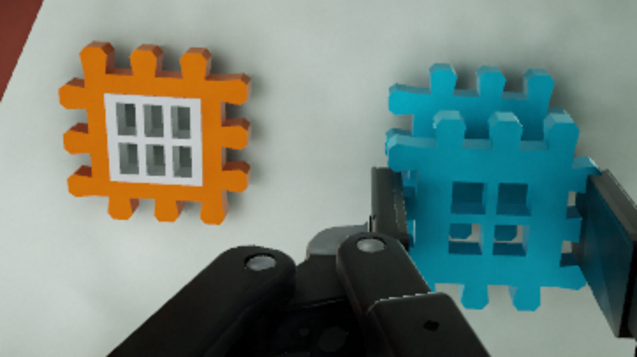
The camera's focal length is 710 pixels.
Is the orange block at pixel x=153, y=83 right of the gripper or left of it?
[A] left [B] right

[A] left

Measure how far the orange block at pixel x=153, y=83 sits above or below the gripper's centerline in the wrist view.
[A] 24 mm down [B] 24 mm up

[B] 24 mm up

how far forward must the claw go to be level with the orange block at pixel x=153, y=83
[A] 89 mm [B] 20 mm [C] 43 mm

[B] 20 mm

